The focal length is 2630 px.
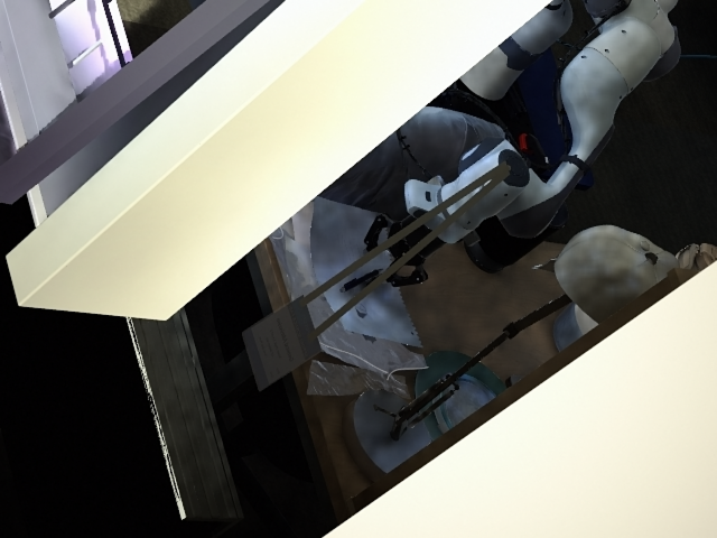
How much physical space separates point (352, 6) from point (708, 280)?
75.9 cm

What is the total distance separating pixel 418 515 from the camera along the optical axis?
3.429 m

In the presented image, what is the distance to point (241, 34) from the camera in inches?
150.26

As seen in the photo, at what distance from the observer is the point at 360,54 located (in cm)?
372.7

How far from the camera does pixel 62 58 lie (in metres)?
4.289

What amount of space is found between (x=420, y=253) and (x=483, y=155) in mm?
199

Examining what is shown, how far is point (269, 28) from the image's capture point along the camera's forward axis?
12.266 feet

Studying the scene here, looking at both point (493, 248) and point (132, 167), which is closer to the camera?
point (132, 167)

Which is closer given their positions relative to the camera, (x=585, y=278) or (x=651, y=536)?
(x=651, y=536)

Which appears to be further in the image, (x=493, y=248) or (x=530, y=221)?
(x=493, y=248)

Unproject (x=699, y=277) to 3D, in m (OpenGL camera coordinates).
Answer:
(0.405, -0.010, -3.118)

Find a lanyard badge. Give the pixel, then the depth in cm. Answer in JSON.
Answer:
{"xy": [272, 336], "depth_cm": 414.4}

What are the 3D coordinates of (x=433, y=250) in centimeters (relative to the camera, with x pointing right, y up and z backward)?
(12.5, 3.1, -440.9)

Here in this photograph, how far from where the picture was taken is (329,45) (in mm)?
3681

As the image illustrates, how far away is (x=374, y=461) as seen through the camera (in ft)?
14.020

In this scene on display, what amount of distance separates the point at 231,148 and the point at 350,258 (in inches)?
26.79

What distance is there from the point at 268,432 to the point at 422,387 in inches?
12.66

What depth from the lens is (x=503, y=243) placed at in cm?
472.6
